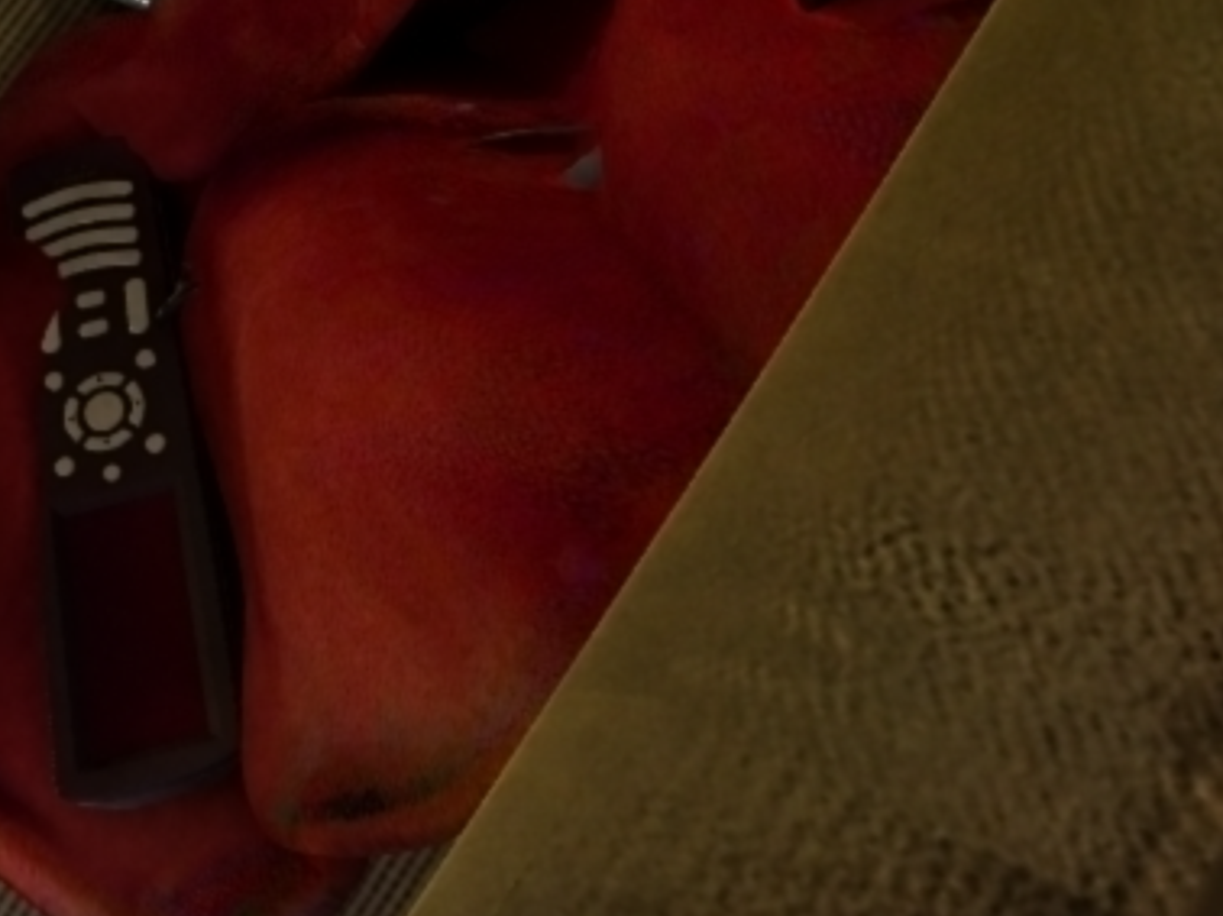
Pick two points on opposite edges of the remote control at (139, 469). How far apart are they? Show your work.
True size ≈ 5.3 cm
Opposite edges: (42, 479), (203, 464)
Size in the image = √((203 - 42)² + (479 - 464)²) = 162 px
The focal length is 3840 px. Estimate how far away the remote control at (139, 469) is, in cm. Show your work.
Depth = focal length · true size / size in the image = 3840 · 5.3 / 162 = 125.6 cm
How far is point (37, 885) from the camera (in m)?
1.214
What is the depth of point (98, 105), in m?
1.310
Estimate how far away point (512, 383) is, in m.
1.125
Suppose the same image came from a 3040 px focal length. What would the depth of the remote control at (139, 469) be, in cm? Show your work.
Depth = focal length · true size / size in the image = 3040 · 5.3 / 162 = 99.5 cm
